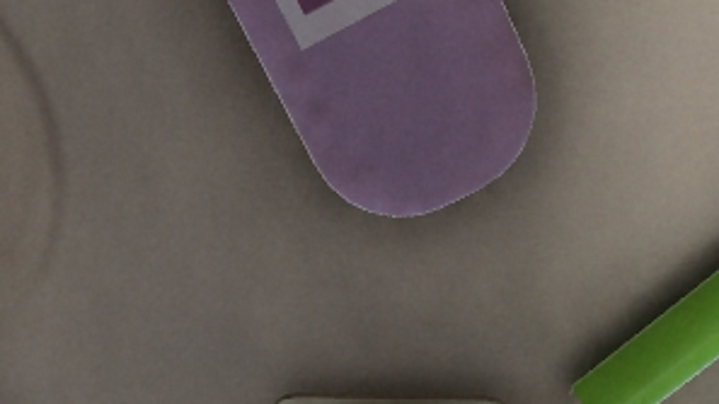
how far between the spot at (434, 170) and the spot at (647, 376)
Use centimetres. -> 4.2
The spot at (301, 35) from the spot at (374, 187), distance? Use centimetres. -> 2.0
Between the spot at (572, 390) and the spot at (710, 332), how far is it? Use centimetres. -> 2.0
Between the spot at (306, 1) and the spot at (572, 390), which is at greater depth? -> spot at (572, 390)
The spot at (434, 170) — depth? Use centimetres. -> 8.6
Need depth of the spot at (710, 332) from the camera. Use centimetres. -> 9.6
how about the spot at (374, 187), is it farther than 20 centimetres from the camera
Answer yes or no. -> No
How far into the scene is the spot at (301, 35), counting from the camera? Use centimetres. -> 8.3
